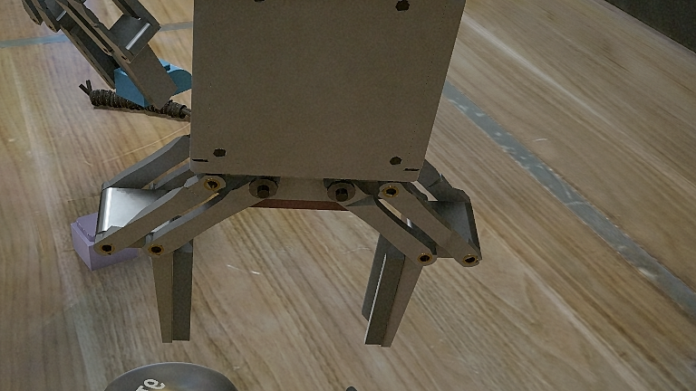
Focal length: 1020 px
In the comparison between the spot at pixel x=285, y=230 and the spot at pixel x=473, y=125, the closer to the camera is the spot at pixel x=285, y=230.
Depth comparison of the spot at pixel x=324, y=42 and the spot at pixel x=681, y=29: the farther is the spot at pixel x=681, y=29.
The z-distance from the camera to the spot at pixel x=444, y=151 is 80.4 centimetres.
